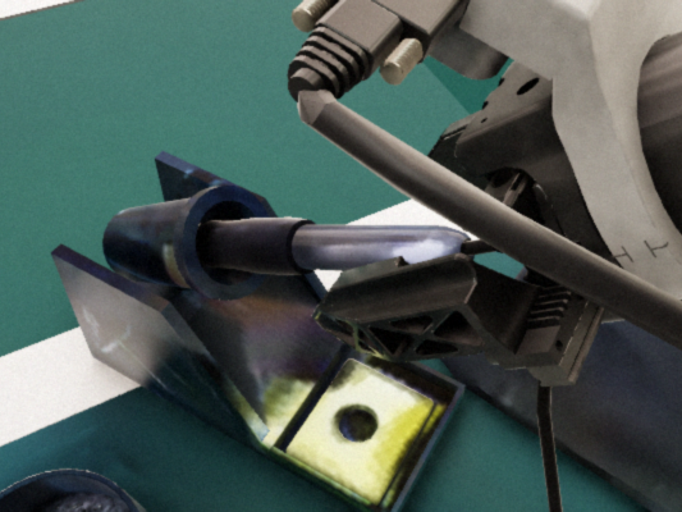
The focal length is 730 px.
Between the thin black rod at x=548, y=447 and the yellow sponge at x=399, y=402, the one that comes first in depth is the thin black rod.
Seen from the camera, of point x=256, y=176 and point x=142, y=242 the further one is point x=256, y=176.
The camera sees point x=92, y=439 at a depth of 14 in.
